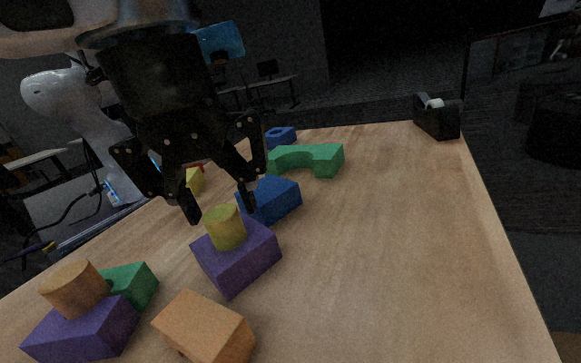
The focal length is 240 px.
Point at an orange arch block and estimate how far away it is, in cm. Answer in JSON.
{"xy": [199, 332], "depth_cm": 17.7}
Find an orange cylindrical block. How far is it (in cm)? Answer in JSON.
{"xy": [65, 291], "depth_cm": 20.7}
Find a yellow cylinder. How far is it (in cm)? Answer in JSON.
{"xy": [227, 236], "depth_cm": 24.8}
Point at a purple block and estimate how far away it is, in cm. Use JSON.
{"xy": [251, 260], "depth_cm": 24.9}
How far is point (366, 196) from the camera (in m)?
0.352
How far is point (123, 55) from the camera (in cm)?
15.6
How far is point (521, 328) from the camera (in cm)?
16.9
